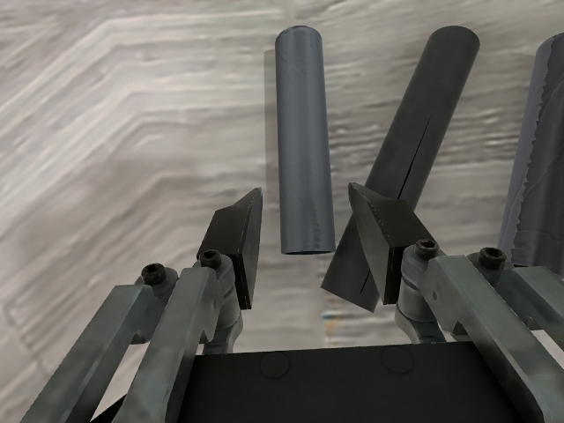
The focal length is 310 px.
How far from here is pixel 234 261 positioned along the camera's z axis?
84mm

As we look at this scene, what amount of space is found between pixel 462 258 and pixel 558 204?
12.5 centimetres

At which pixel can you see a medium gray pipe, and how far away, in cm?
(299,173), 15.3 cm

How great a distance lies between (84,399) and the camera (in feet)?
0.141

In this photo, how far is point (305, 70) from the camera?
0.165 m

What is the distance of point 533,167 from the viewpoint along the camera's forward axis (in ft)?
0.503

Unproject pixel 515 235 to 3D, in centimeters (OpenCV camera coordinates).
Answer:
(11.2, 1.2, 14.9)

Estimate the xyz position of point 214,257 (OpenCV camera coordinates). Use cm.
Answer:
(-1.6, 1.1, 7.4)

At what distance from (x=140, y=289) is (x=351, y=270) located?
10.3 cm

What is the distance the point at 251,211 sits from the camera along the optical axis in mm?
104

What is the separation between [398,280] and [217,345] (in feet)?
0.167

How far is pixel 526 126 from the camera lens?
0.542 ft

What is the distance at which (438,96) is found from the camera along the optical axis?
0.157 meters

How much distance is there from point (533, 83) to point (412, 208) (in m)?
0.104

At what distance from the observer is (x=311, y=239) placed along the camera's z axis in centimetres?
14.6

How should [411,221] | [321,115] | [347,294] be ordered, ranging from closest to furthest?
[411,221], [347,294], [321,115]

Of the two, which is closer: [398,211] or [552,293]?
[552,293]

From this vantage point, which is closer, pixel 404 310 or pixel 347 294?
pixel 404 310
